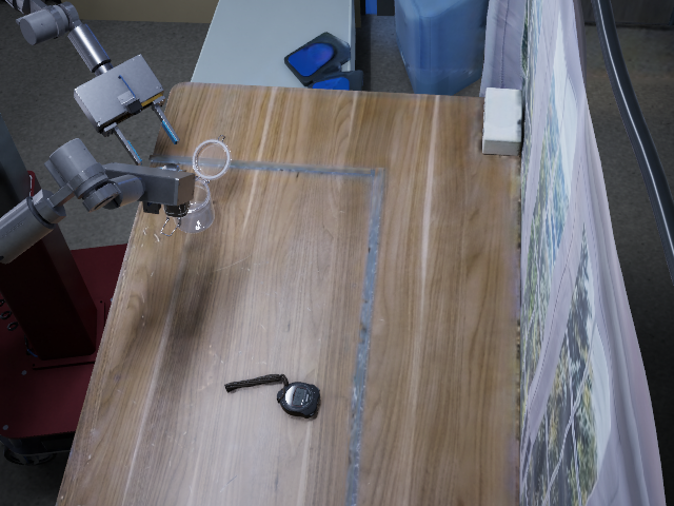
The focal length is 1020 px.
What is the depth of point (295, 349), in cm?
179.0
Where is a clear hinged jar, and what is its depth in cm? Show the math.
Pixel: (211, 154)
Endpoints: (184, 231), (224, 136)
Size in pixels = sqrt((224 - 184)^2 + (231 - 136)^2) = 103 px
Real size ≈ 19.6 cm
Depth = focal length * real size / size in pixels = 1020 * 19.6 / 103 = 194.1 cm
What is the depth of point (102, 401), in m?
1.75
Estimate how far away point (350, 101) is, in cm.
212.2
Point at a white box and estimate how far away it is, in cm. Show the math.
Pixel: (504, 119)
Endpoints: (483, 121), (522, 122)
Size in pixels = sqrt((522 - 483)^2 + (122 - 121)^2) = 39 px
Real size ≈ 7.5 cm
Depth = focal length * real size / size in pixels = 1020 * 7.5 / 39 = 196.2 cm
